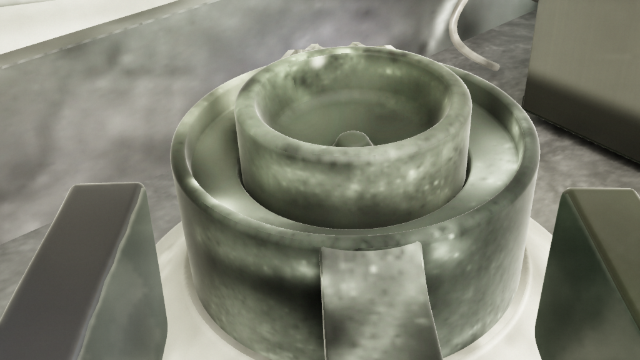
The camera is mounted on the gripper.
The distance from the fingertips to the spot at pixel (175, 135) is 126 millimetres.
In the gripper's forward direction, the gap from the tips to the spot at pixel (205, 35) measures 375 millimetres.
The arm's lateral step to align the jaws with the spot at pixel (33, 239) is 174 millimetres to the left.
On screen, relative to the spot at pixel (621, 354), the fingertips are higher.
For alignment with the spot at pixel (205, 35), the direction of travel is left.
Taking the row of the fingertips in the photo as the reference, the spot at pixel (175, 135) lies above it.
